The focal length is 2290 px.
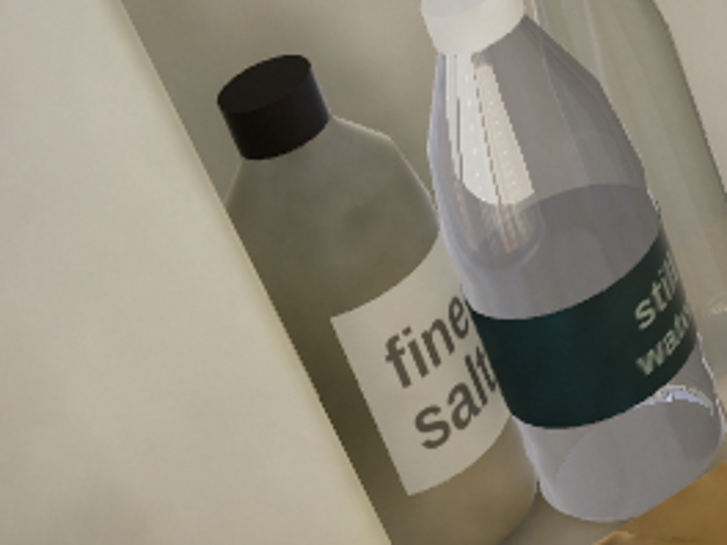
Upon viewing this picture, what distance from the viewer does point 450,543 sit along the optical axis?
0.901 meters

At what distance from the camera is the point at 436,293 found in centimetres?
86.0

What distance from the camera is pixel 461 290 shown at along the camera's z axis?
2.876 feet

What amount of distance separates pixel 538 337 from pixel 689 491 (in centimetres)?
8.5

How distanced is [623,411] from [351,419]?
4.06 inches

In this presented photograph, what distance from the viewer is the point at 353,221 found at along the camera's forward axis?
833 millimetres

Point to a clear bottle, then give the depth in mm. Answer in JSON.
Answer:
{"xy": [615, 367], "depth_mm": 851}

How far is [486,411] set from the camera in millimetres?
889

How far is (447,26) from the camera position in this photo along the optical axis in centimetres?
80.4

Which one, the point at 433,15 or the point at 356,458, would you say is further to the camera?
the point at 356,458

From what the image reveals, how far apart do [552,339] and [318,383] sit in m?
0.091

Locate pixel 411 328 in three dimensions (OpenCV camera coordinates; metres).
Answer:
(0.018, 0.021, 0.855)

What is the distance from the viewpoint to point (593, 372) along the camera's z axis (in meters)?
0.850

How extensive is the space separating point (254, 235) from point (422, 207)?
0.065 metres

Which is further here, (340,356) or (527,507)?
(527,507)

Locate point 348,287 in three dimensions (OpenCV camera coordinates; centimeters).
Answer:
(-0.6, 0.6, 83.9)

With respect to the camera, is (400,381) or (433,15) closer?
(433,15)

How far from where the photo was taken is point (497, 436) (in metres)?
0.895
